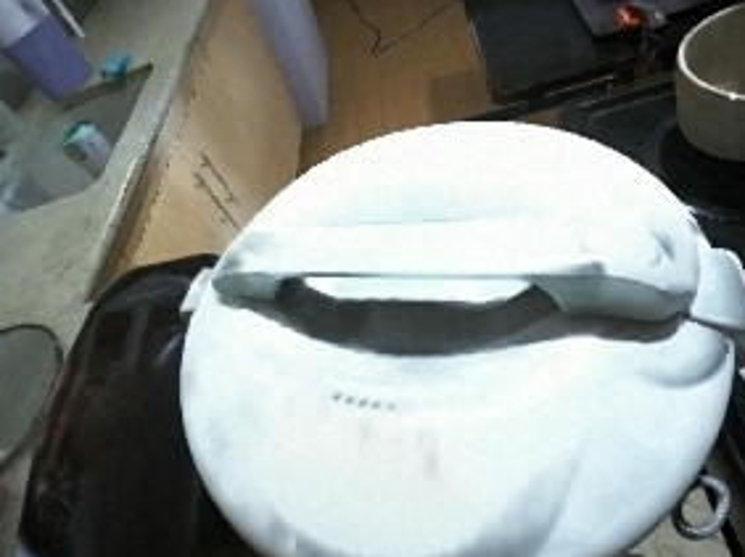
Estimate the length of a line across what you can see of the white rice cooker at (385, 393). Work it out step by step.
Real size ~ 23.0 cm
Endpoints: (192, 458), (744, 275)
Apparent size = sqrt((744 - 192)**2 + (458 - 275)**2) = 582 px
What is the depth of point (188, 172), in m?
1.149
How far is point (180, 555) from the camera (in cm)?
22.6
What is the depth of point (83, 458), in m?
0.271
